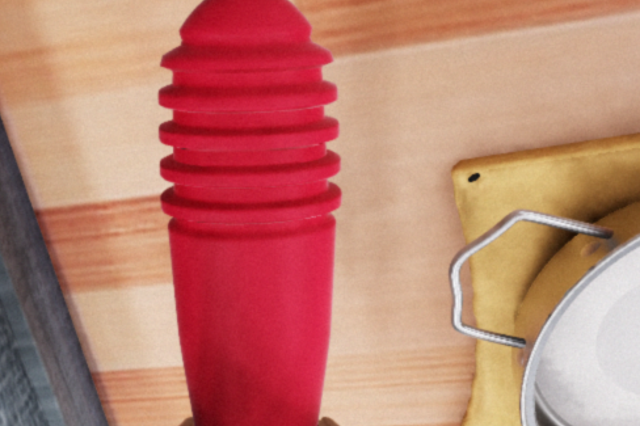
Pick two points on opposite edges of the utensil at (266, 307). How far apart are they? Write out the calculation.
Actual size ≈ 2.2 cm
Edge pixels: (175, 310), (332, 306)
Size in pixels = √((332 - 175)² + (310 - 306)²) = 157 px
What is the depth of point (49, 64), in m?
0.188
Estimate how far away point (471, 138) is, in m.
0.182
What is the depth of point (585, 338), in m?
0.194
